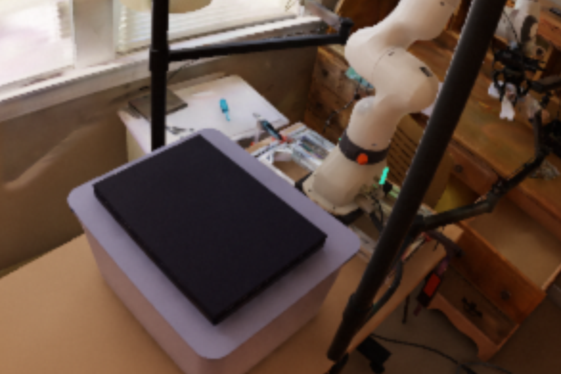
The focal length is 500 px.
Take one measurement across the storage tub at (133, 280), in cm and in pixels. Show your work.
Real span ≈ 40.1 cm
Edge pixels: (128, 309), (281, 178)
Apparent span = √((281 - 128)² + (309 - 178)²) = 201 px
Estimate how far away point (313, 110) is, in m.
2.156
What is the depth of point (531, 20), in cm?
126.5
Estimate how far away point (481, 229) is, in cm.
148.9
